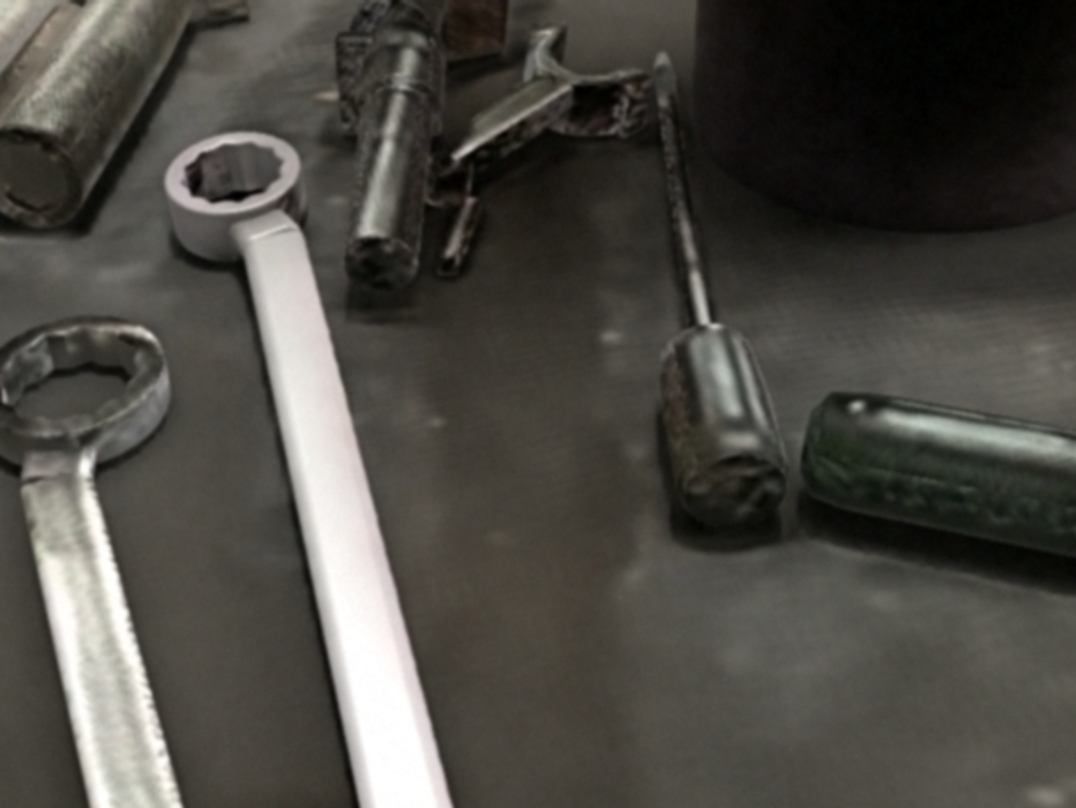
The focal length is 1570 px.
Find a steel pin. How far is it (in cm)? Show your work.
Position in the image: (106, 36)
Edge pixels: (37, 69), (129, 125)
Size in the image = sqrt((129 - 37)^2 + (125 - 69)^2) = 108 px
Real size ≈ 2.9 cm
Distance from the camera = focal length * real size / size in the image = 1570 * 2.9 / 108 = 42.2 cm
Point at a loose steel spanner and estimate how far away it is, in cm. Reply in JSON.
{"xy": [117, 718], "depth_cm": 28.9}
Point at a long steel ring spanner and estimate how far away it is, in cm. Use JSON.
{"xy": [367, 630], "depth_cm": 29.0}
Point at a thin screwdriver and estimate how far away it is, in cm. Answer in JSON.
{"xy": [718, 477], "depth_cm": 30.1}
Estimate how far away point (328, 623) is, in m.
0.293
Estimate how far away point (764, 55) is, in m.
0.369
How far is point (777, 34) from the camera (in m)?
0.363
